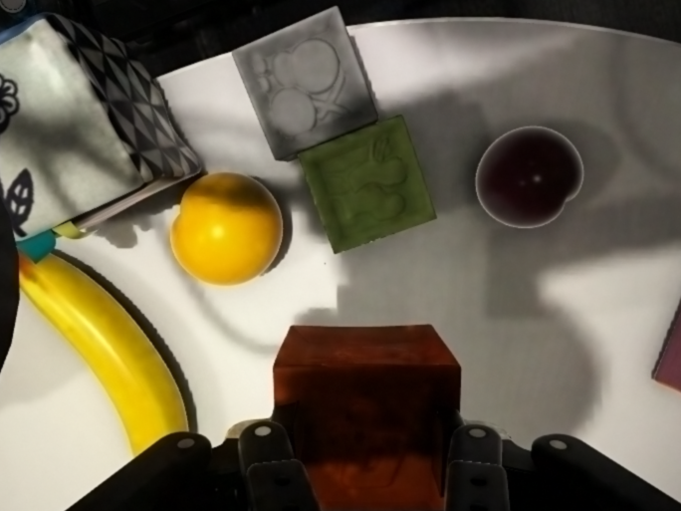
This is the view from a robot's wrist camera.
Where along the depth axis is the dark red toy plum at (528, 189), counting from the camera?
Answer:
26.1cm.
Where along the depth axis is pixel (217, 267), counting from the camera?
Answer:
26.6cm.
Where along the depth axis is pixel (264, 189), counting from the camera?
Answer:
28.2cm.
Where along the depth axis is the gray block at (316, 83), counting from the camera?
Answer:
24.8cm.
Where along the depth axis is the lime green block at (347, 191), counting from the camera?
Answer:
25.9cm.
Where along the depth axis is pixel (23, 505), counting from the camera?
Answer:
34.7cm.
